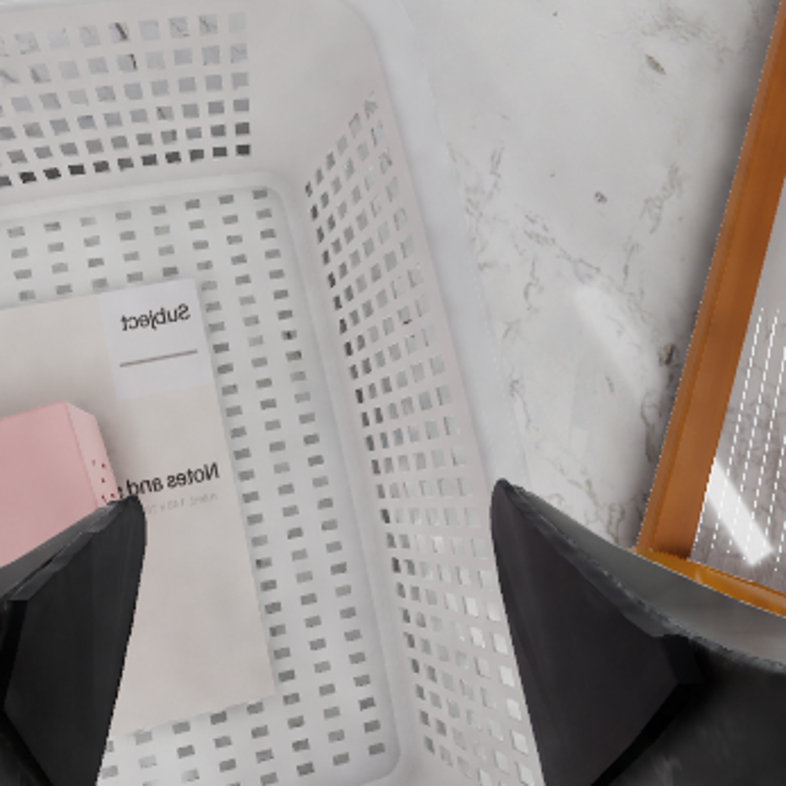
Q: Sideways adjustment for the white plastic basket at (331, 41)? I need it in mm.
A: right: 9 mm
Q: Relative to the hand, does the spot at (644, 103) fall on the left or right?
A: right
Q: Question for the scene: gripper goes 80 mm ahead in its facing direction — is the white plastic basket still beyond it?
A: yes
Q: find the forward offset of the spot at (644, 103) from the fingertips along the gripper's axis
I need it in mm.
A: 278 mm
